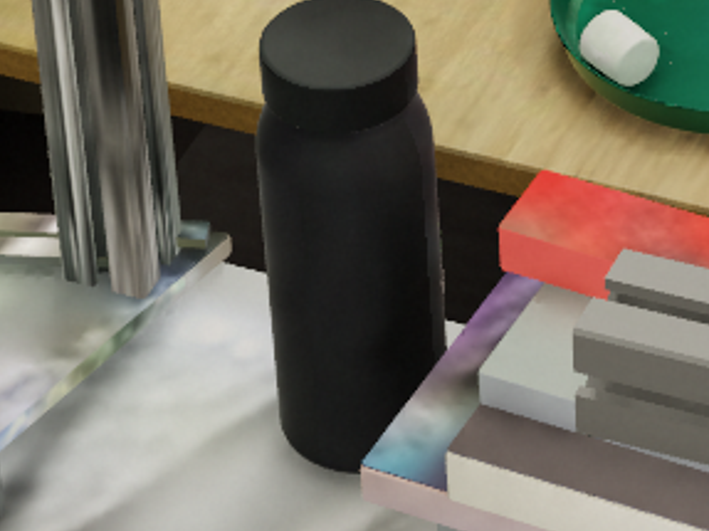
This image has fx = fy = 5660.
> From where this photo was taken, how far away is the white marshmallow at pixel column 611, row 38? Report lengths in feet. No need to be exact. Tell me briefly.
Roughly 9 ft from the viewpoint.
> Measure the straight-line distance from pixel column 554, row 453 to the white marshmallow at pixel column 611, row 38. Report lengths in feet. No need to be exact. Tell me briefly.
Estimated: 1 ft.
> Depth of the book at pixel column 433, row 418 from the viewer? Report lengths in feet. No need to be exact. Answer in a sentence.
It's roughly 8 ft from the lens.
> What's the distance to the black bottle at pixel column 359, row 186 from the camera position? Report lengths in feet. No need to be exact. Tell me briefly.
8 ft or so.
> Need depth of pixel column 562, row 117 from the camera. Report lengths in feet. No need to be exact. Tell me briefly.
Somewhere near 9 ft.
